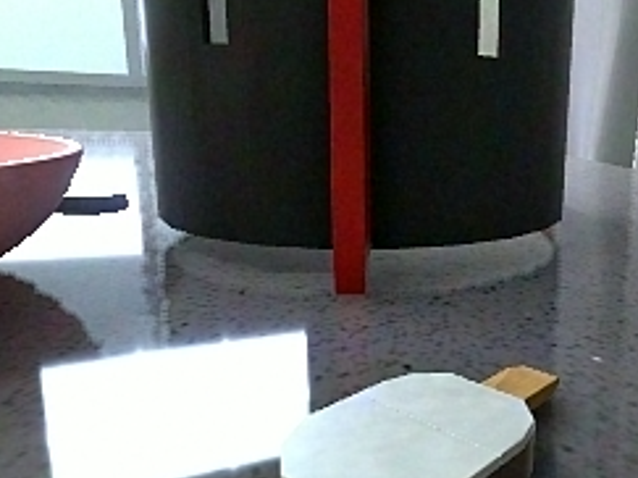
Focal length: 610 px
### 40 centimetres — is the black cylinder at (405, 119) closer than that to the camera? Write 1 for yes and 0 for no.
1

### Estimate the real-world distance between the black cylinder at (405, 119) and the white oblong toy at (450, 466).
Approx. 12.1 centimetres

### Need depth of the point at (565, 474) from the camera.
Approx. 7.8 centimetres

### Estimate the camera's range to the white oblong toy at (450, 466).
Approx. 7.0 centimetres

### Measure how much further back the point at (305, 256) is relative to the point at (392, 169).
Approx. 3.3 centimetres

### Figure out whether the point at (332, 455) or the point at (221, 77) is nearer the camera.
The point at (332, 455)

